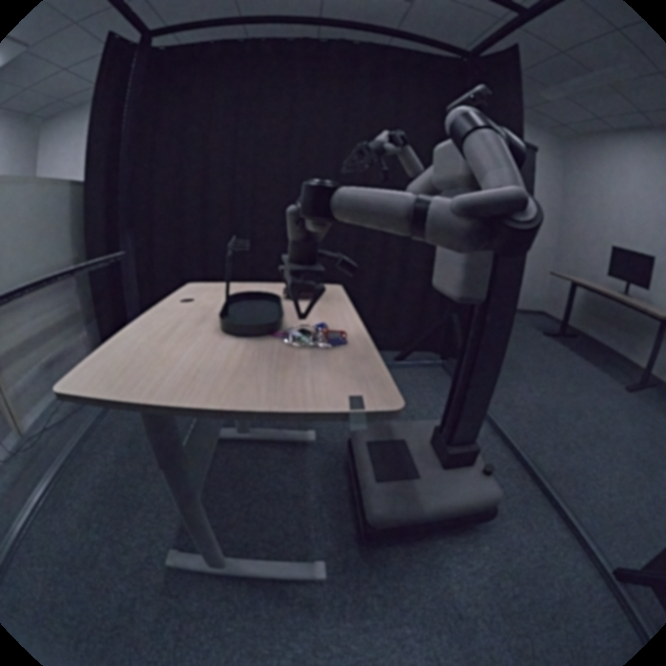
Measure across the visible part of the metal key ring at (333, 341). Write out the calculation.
Physical size ≈ 13.3 cm
Opposite edges: (284, 332), (346, 337)
Size in the image = √((346 - 284)² + (337 - 332)²) = 62 px
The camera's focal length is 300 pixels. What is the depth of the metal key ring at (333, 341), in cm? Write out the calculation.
Depth = focal length × physical size / size in the image = 300 × 13.3 / 62 = 64.4 cm
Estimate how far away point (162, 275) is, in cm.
194.7
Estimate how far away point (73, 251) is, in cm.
149.7
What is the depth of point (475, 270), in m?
0.657
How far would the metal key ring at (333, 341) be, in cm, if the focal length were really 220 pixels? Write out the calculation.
Depth = focal length × physical size / size in the image = 220 × 13.3 / 62 = 47.2 cm
